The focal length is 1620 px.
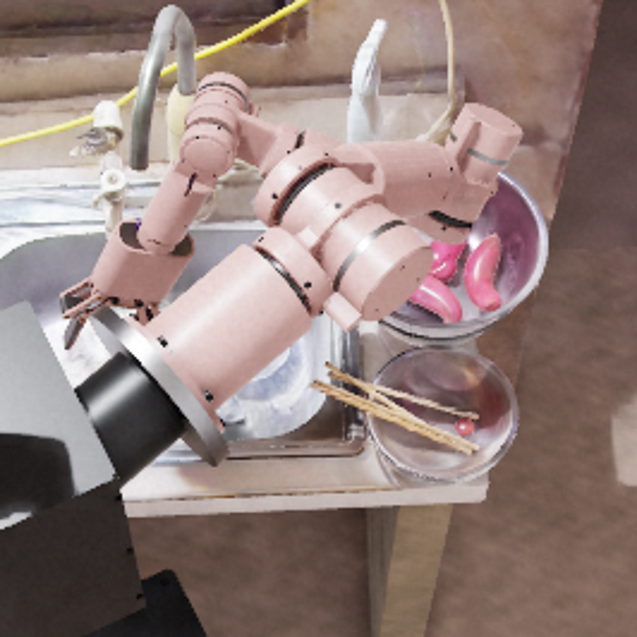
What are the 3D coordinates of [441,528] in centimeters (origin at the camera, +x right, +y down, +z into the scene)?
(16.2, 27.5, 212.6)

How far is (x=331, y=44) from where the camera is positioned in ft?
6.80

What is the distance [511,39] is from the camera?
2.09m

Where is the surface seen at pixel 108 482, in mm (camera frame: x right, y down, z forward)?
(-159, 124, 1217)

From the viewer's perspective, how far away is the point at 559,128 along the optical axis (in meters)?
2.23

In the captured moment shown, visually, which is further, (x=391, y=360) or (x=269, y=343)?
(x=391, y=360)

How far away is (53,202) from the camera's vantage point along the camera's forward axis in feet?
7.05

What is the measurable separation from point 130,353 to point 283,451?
68.1cm

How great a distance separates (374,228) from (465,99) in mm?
862

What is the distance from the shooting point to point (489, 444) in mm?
1950

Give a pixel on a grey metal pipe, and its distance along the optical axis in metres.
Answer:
[154, 61], 1.732 metres

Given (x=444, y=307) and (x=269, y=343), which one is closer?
(x=269, y=343)

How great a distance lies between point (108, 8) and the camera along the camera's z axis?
2026mm

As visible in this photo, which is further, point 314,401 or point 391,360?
point 314,401

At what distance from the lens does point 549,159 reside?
7.505ft

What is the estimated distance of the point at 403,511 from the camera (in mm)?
2076

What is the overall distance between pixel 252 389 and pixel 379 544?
39.3 cm

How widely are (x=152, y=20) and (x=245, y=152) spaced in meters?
0.46
